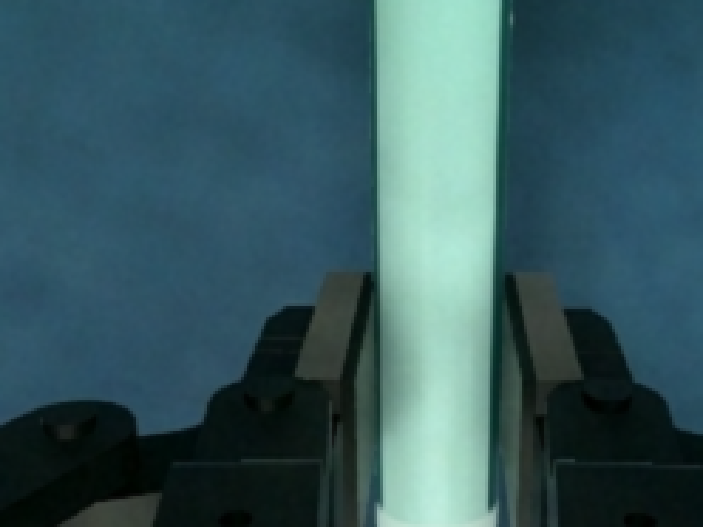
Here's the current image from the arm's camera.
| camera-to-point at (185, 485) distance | 9 centimetres |
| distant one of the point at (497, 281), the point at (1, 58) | the point at (1, 58) |
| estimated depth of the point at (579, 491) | 9 centimetres |
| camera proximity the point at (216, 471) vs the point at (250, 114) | the point at (216, 471) |
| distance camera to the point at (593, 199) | 22 centimetres |
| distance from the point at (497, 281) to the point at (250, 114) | 8 centimetres |
